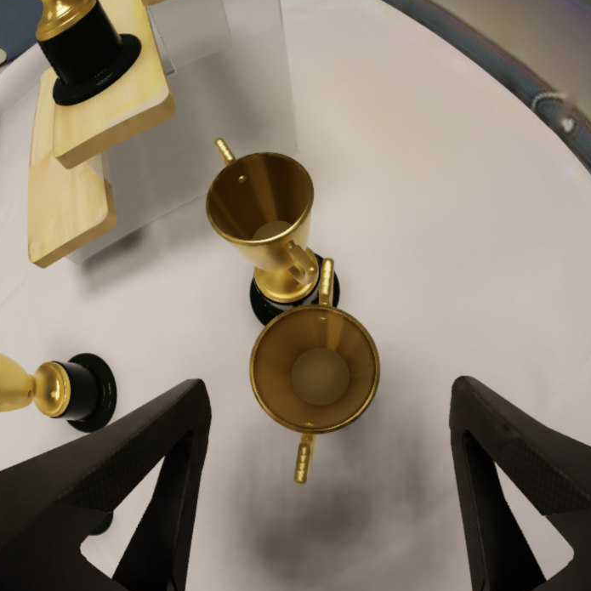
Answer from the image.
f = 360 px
Vertical end effector aim correction toward the spot at (507, 196) (wrist cam):
up
side shift to align with the spot at (33, 360):
20 centimetres left
camera-to-gold trophy at pixel (311, 389) distance:
12 centimetres
approach-axis distance from the gripper tips to the spot at (507, 196):
14 centimetres
jaw tips to the spot at (436, 362) forward along the approach axis:
7 centimetres
sideways alignment to the spot at (507, 196):
11 centimetres right
